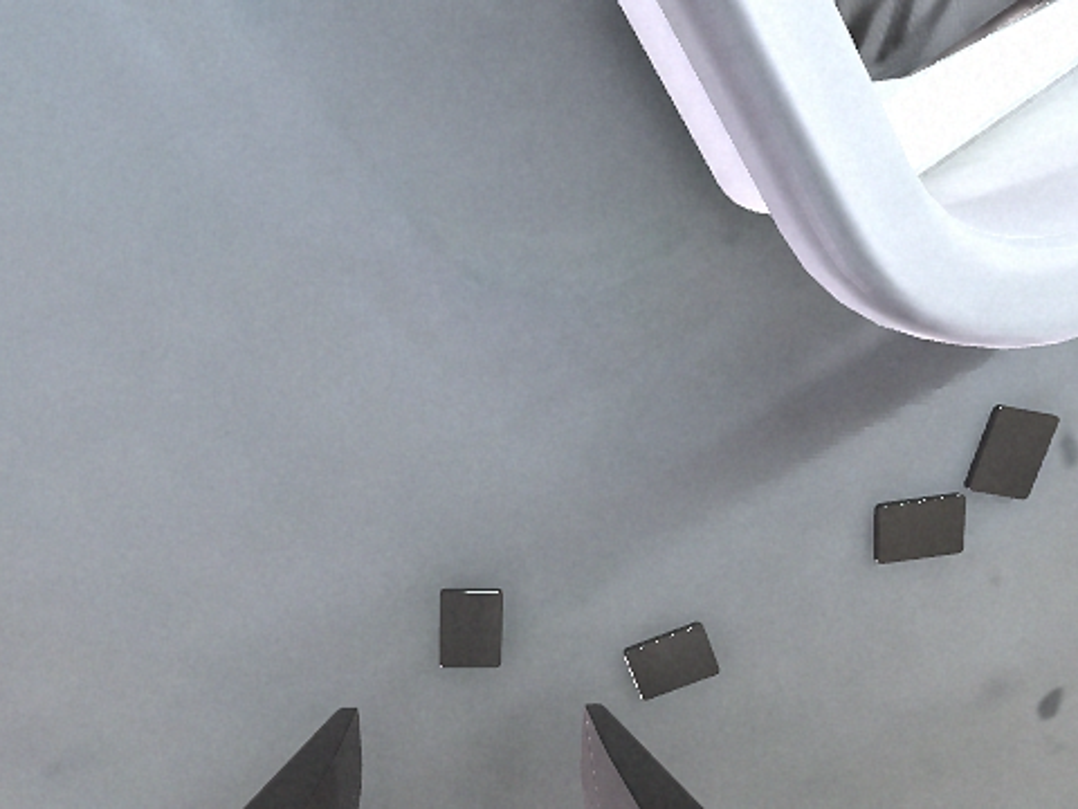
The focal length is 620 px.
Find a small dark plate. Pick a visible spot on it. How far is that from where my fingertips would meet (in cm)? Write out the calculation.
Where the fingertips would meet: pixel (471, 737), depth ≈ 10.0 cm
Small dark plate: pixel (483, 623), depth ≈ 13.4 cm
Forward = object depth − fingertip depth = 13.4 − 10.0 = 3.4 cm
Right of the fingertips ≈ 0.2 cm
Down from the fingertips ≈ -0.7 cm
Straight-line distance = √(forward² + right² + down²) = √(3.4² + 0.2² + (-0.7)²) = 3.5 cm
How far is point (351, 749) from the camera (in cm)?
9.2
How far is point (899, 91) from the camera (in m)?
0.098
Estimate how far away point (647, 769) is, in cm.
7.6
